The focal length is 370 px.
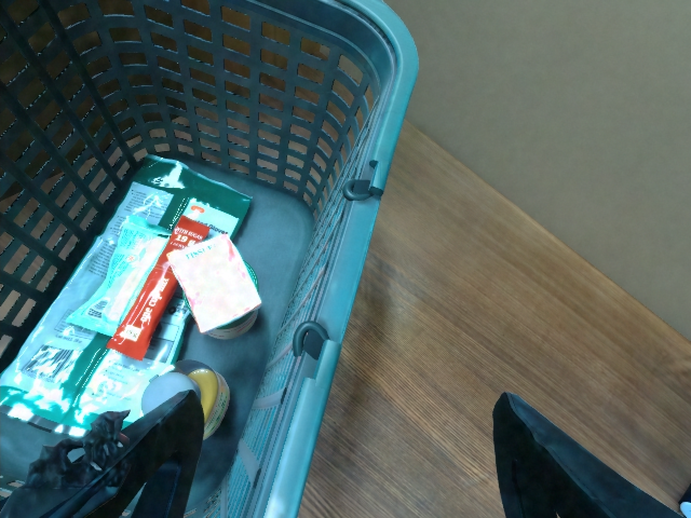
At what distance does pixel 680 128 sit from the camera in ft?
1.325

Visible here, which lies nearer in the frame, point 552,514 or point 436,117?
point 552,514

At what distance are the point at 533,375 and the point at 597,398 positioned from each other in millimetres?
95

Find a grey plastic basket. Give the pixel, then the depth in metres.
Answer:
(272, 231), 0.465 metres

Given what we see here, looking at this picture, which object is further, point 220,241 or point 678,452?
point 678,452

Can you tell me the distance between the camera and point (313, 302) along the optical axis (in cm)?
20.3

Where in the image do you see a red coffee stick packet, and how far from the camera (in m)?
[158, 284], 0.365 m

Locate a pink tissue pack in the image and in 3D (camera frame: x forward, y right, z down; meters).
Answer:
(204, 277), at (0.311, -0.119, 0.016)

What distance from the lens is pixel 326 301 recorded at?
0.183 m

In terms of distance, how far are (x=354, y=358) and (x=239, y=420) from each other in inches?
5.79

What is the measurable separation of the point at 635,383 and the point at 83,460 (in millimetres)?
657

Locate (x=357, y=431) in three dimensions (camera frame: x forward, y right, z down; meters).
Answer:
(0.417, 0.014, 0.195)

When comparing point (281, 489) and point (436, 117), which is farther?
point (436, 117)

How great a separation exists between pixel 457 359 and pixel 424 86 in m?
0.408

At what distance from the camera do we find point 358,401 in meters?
0.430

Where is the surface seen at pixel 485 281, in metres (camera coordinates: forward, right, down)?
(0.533, 0.202, 0.032)

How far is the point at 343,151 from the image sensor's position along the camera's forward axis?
22.55 inches

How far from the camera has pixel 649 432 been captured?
493 millimetres

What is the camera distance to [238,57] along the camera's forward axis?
0.333m

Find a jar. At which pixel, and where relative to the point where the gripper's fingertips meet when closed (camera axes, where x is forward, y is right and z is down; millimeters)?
(244,325), offset (270, -101, 25)

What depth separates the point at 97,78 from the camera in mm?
344
